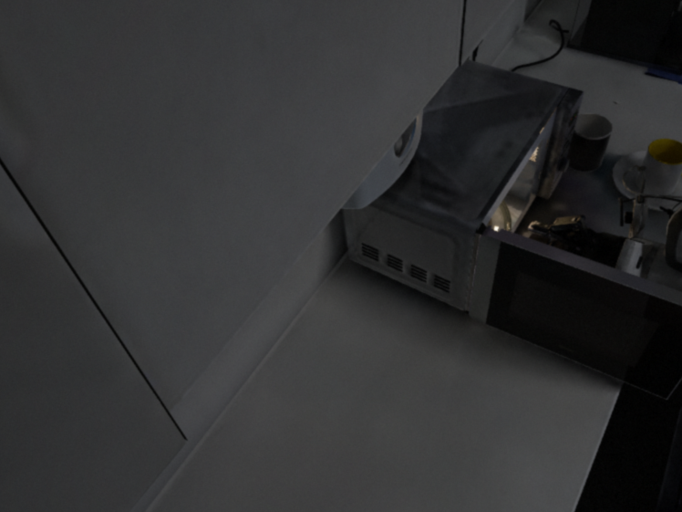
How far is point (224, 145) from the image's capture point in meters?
0.353

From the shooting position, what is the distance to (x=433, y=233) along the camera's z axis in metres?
1.055

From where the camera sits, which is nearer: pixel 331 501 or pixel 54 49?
pixel 54 49

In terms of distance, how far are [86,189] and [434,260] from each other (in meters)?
0.876

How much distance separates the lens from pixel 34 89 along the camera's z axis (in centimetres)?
23.9

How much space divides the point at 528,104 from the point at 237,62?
3.167 ft

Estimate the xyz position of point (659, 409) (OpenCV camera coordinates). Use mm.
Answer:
(1019, 490, 1978)

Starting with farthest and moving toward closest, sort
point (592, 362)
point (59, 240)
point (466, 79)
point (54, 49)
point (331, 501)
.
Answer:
point (466, 79) > point (592, 362) > point (331, 501) > point (59, 240) > point (54, 49)

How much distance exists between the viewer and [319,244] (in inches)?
46.78

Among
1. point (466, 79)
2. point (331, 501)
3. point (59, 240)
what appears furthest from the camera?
point (466, 79)

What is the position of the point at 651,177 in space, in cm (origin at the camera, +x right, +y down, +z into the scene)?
(66.3, -16.7, 131.8)

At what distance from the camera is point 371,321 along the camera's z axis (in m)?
1.205

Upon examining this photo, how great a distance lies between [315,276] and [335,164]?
75.7 cm

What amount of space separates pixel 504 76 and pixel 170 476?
977mm

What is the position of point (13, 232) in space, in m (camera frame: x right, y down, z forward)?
(-0.121, -0.009, 0.229)

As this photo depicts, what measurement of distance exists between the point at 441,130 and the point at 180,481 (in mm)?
769

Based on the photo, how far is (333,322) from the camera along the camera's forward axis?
1211 millimetres

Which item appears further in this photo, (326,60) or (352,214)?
(352,214)

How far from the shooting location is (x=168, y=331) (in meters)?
0.374

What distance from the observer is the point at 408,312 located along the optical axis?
1.212 m

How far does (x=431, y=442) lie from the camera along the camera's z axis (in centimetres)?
104.4

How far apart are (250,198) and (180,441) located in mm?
160

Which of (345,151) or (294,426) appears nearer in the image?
(345,151)
